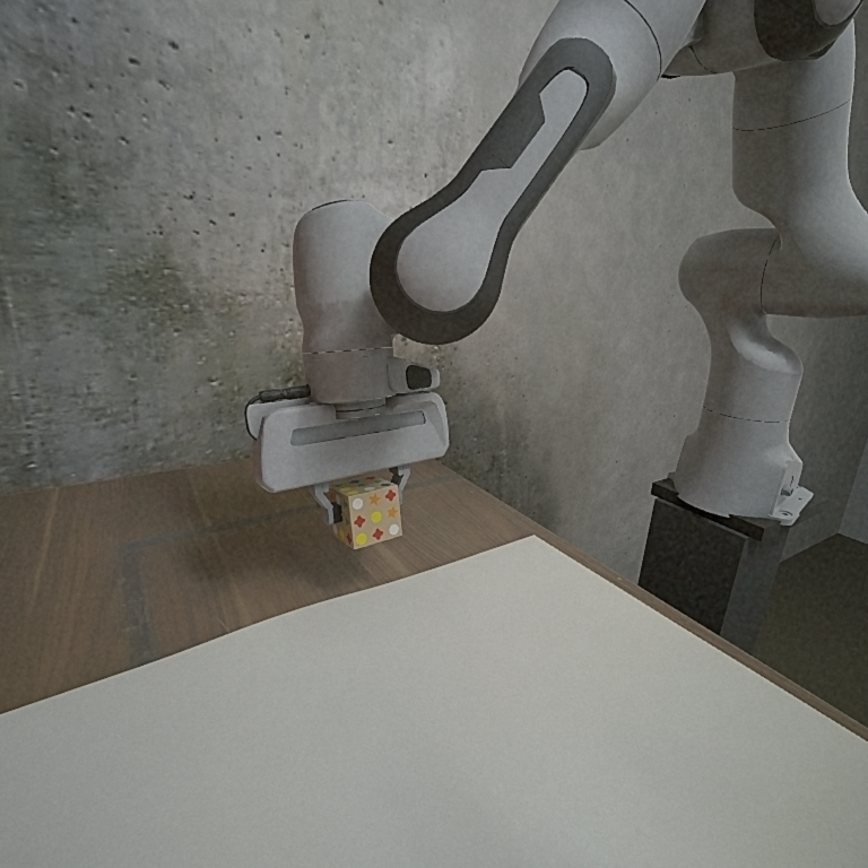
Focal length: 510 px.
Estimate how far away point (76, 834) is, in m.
0.29
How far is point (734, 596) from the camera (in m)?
0.73
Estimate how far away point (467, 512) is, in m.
0.72
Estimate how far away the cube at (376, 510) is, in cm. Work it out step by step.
Actual size ≈ 5.7 cm
Edges: (342, 515), (399, 508)
Size in the image = √((399 − 342)² + (515 − 508)²) = 57 px
Distance from the camera = focal length × actual size / size in the image = 510 × 5.7 / 57 = 51.0 cm
